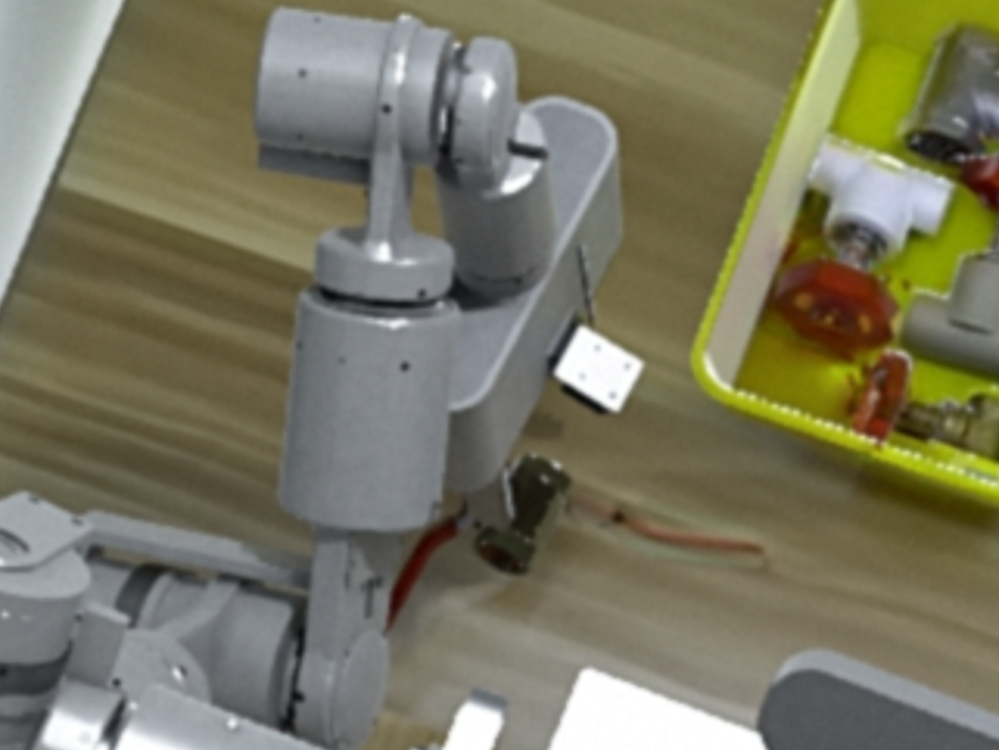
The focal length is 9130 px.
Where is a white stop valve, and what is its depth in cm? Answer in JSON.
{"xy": [823, 287], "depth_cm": 426.4}
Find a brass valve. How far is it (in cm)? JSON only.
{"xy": [994, 406], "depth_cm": 427.7}
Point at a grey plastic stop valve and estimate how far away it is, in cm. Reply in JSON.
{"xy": [994, 325], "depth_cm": 428.2}
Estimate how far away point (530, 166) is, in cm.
396.5
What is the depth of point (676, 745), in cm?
363.6
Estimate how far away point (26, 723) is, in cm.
368.7
